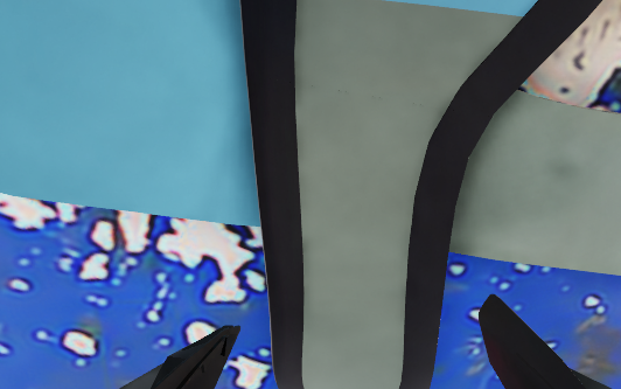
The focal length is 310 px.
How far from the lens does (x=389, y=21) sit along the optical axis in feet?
0.22

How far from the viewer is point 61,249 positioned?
11.8 cm

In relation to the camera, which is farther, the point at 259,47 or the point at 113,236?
the point at 113,236

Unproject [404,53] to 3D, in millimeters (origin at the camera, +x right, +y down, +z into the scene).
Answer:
(22, -34, 71)

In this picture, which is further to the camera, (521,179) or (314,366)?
(314,366)

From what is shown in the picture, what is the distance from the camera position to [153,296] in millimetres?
122

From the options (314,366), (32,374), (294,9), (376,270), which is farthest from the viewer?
(32,374)

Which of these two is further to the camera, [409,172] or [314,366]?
[314,366]

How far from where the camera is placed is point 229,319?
0.12 m

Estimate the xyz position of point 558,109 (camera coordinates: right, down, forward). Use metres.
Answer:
(0.065, -0.023, 0.078)

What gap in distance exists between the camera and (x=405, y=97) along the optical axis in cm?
7.6

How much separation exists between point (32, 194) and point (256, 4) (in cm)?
6.1

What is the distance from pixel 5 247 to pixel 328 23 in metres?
0.14

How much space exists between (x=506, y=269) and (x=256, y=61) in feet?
0.36

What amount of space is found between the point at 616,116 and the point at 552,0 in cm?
3.6

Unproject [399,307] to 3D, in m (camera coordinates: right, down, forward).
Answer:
(0.026, 0.032, 0.089)

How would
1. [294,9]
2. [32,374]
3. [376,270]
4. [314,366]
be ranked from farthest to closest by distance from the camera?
1. [32,374]
2. [314,366]
3. [376,270]
4. [294,9]

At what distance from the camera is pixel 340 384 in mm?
112

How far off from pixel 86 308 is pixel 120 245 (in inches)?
1.29

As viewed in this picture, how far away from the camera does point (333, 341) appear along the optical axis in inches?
3.86

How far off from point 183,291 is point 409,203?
0.09 m

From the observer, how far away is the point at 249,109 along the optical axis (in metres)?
0.08

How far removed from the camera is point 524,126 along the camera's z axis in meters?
0.08
